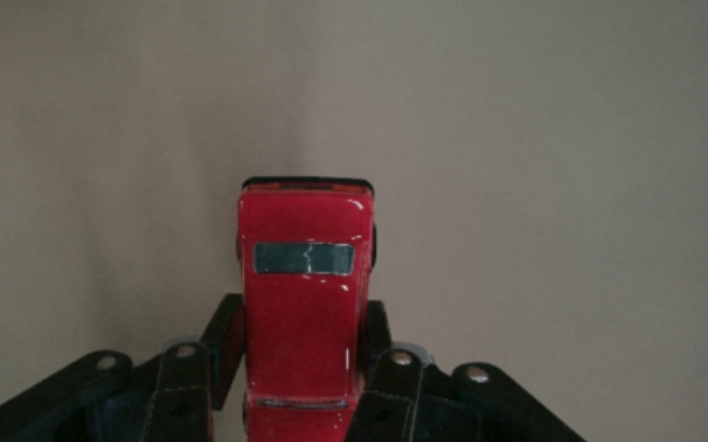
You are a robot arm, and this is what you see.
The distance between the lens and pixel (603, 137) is 9in.
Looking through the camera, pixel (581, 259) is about 10in away.
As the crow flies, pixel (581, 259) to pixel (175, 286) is 9in.
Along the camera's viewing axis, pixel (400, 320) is 10in out.
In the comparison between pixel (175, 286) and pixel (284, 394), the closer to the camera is pixel (284, 394).
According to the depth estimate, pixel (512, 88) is 9in from the camera.
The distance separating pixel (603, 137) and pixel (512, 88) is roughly 2in.
